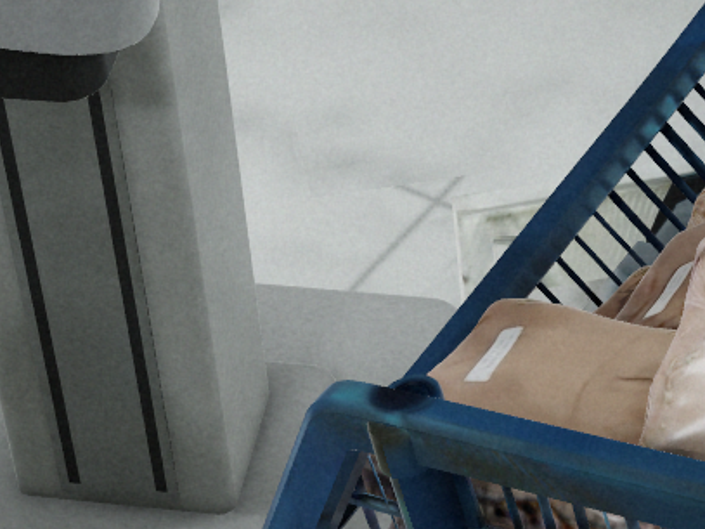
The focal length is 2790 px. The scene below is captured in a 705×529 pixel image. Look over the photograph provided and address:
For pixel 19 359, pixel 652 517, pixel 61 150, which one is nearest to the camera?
pixel 652 517

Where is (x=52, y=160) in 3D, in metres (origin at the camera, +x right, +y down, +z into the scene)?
(-0.226, -0.078, 2.107)

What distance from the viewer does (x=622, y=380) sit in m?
1.219

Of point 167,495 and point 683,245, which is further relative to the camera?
point 167,495

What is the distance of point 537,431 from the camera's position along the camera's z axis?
111.5cm

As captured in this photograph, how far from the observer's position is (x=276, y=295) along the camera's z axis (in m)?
2.606

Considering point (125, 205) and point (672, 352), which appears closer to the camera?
point (672, 352)

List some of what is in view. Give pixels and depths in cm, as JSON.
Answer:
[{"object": "blue crate", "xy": [432, 505], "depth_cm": 117.1}]

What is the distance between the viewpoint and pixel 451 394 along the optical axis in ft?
4.080

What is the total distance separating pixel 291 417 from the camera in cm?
243.3

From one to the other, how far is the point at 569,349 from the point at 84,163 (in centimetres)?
91.5

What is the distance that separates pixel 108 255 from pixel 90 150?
0.355 ft

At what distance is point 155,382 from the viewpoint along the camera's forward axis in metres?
2.255

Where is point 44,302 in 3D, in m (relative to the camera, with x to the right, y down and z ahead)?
(-0.245, 0.030, 2.215)

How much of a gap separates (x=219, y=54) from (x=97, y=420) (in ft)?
1.096

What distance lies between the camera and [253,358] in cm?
238.2

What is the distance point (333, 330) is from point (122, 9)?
0.795 m

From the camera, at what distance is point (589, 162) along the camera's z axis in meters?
1.453
